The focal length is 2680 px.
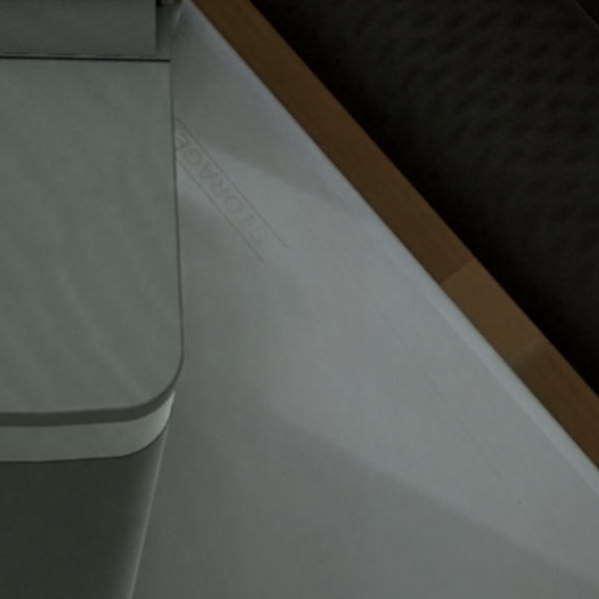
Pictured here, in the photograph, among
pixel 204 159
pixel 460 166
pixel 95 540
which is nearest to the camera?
pixel 95 540

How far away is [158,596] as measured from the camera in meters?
1.11

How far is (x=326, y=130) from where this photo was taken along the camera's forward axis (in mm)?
1273

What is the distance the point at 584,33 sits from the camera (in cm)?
134.0

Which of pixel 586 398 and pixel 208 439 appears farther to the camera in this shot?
pixel 586 398

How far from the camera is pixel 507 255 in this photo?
1304 millimetres

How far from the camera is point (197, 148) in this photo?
3.957ft

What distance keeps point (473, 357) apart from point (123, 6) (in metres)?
0.35

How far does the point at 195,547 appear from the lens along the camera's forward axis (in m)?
1.12

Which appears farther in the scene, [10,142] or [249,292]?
[249,292]

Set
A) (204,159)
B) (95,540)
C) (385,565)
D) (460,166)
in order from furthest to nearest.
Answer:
(460,166)
(204,159)
(385,565)
(95,540)

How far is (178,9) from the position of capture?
1.21 metres

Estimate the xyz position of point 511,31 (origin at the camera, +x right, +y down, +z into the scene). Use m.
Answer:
(0.105, -0.133, 1.331)

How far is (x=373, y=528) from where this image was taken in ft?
3.73

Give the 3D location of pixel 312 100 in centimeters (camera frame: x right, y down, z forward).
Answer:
(0.6, -9.5, 127.9)

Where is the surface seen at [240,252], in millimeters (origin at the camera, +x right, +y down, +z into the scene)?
(-26, -21, 1186)

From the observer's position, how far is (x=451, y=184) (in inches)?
51.77

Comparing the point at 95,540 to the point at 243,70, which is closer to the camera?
the point at 95,540

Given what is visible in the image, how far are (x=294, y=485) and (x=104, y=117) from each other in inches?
12.26

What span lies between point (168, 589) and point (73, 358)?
30.2cm

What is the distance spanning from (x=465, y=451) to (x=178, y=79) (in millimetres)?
218

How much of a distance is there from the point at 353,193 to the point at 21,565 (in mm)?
332

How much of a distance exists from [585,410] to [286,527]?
173 mm
